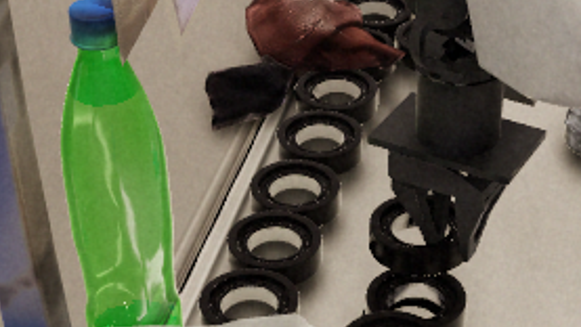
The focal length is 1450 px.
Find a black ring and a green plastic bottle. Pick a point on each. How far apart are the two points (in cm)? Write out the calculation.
Black ring: at (288, 137), depth ≈ 122.8 cm
Green plastic bottle: at (120, 248), depth ≈ 94.7 cm
Difference in the image plane ≈ 12.7 cm
Depth difference = 122.8 - 94.7 = 28.1 cm
Distance = √(difference in the image plane² + depth difference²) = √(12.7² + 28.1²) = 30.8 cm
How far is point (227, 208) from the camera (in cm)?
117.7
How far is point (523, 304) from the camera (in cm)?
110.2
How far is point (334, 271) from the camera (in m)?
1.122
